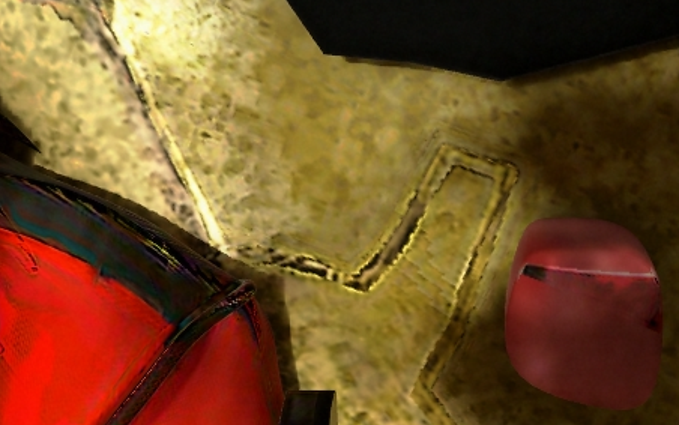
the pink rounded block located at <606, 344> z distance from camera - 29.9 cm
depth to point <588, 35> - 28.9 cm
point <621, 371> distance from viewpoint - 30.1 cm
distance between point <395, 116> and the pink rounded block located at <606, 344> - 9.7 cm
